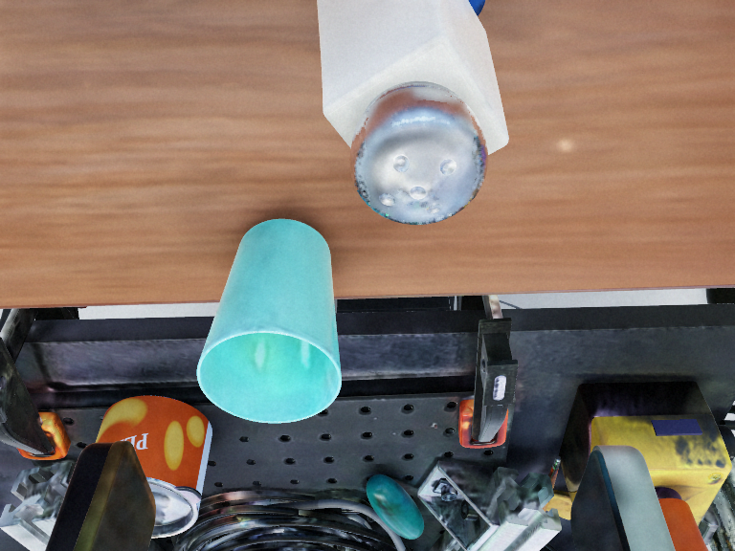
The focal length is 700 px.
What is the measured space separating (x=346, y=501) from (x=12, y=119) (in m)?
0.321

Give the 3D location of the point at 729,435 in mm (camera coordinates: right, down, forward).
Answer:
(222, 98, 429)

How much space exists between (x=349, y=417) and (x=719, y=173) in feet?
0.802

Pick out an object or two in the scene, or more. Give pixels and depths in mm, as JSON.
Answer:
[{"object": "teal cup", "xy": [254, 362], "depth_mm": 267}, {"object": "white shaker", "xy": [441, 137], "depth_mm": 120}]

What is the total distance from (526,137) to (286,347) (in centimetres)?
12.1

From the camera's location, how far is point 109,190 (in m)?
0.266

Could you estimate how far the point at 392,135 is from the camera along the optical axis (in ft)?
0.394

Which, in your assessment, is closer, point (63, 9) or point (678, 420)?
point (63, 9)

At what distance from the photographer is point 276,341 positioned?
0.906 feet

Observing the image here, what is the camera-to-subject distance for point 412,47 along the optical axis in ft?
0.423

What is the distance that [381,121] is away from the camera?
12.1 cm

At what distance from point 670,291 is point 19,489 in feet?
3.993

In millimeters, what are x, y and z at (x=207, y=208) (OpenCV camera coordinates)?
(-62, -26, 271)

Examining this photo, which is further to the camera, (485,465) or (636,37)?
(485,465)

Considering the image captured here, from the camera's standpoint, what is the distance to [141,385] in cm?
42.0

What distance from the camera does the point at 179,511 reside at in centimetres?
39.5

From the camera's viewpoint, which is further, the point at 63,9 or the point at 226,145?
the point at 226,145

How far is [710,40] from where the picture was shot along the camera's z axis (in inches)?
8.94
